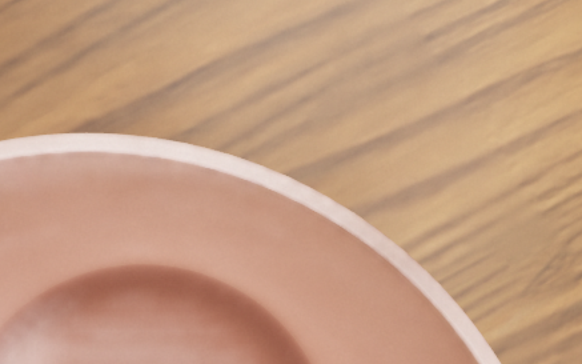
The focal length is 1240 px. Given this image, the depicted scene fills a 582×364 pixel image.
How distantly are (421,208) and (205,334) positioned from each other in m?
0.05

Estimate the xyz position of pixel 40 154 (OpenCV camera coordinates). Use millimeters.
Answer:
(-19, -2, 95)

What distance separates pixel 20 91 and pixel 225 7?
36 mm

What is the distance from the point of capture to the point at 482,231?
0.20 m

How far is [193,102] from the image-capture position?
0.666 ft

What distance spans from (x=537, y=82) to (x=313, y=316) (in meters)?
0.08

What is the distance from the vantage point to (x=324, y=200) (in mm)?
96

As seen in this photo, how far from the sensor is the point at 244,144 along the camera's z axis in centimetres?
20.3

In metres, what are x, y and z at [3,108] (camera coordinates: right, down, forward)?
(-0.047, -0.012, 0.201)

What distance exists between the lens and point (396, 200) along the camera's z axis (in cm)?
20.4

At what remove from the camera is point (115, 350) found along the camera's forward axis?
0.575ft

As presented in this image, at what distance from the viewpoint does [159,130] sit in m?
0.20

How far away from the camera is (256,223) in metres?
0.12

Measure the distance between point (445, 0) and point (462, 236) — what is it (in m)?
0.04

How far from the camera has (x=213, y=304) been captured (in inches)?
6.93

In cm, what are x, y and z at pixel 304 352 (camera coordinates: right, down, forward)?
(0.2, 2.4, 17.2)
